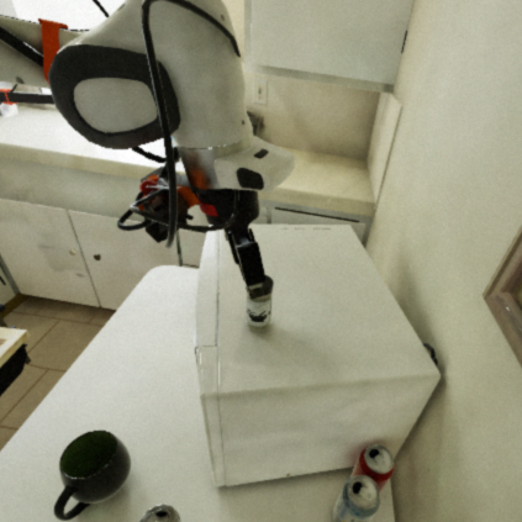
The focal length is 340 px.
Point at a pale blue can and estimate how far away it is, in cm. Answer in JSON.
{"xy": [365, 502], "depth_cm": 57.0}
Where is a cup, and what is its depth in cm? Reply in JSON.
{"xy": [88, 463], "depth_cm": 65.9}
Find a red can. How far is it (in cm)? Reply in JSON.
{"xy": [369, 459], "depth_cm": 62.9}
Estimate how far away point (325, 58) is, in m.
1.31
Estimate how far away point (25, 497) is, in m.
0.62
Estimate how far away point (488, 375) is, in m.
0.44
